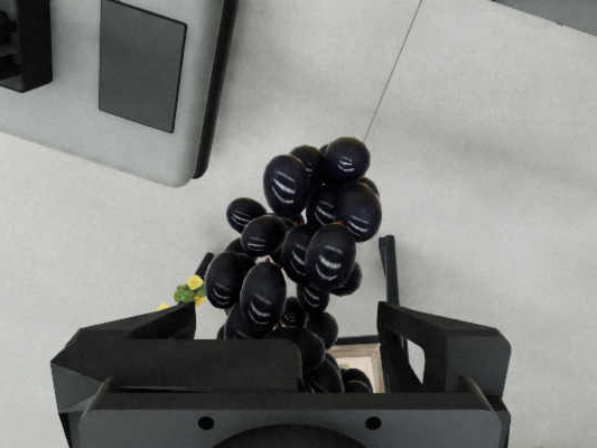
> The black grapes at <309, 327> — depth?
0.212 m
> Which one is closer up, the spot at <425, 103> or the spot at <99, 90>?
the spot at <99, 90>
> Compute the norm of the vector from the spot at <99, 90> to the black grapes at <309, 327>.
0.731 m
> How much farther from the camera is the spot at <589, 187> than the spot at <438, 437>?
0.841 m
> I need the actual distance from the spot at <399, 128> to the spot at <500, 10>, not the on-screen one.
0.278 m
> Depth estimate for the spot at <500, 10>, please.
0.793 m
